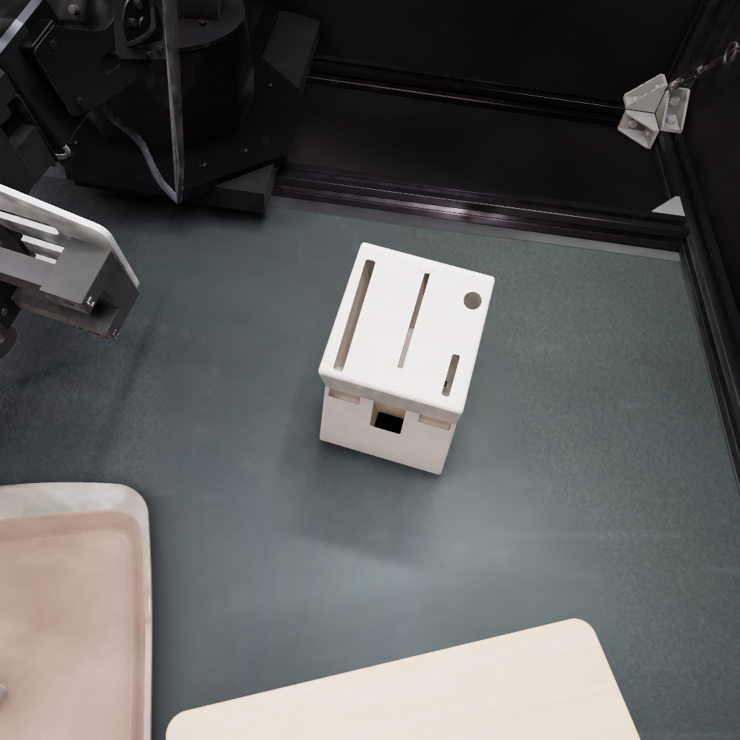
- depth diff point (519, 158) - point (595, 614) (meters): 0.24
- point (608, 457) depth beyond point (301, 671) (meters): 0.09
- farther one between point (627, 668) and point (619, 369): point (619, 369)
- point (499, 337) depth from viewpoint (meters): 0.47
- dist point (619, 369) to point (301, 671) (meters): 0.28
- true distance point (499, 337) to point (608, 457) (meters): 0.11
